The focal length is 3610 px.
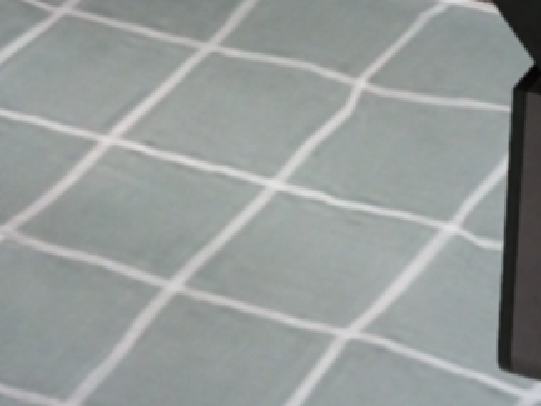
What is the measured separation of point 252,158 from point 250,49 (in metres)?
0.050

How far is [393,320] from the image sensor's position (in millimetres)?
710

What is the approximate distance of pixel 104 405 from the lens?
68.2 cm

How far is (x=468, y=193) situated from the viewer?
753 millimetres

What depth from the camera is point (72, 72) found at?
79.6cm

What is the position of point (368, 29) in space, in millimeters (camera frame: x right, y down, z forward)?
(22, -39, 817)

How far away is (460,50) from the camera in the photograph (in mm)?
809

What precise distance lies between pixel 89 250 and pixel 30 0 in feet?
0.369

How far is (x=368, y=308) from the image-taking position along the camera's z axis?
2.341ft

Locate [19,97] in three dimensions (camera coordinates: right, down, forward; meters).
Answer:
(-0.055, -0.023, 0.785)

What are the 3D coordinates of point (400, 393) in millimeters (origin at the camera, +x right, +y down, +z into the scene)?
(25, 36, 687)

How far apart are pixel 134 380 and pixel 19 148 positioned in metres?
0.091

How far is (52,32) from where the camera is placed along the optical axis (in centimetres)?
81.2

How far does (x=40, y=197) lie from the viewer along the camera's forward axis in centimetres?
74.7

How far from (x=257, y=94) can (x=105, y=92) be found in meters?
0.033

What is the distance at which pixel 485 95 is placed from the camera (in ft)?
2.594

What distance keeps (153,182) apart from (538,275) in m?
0.371
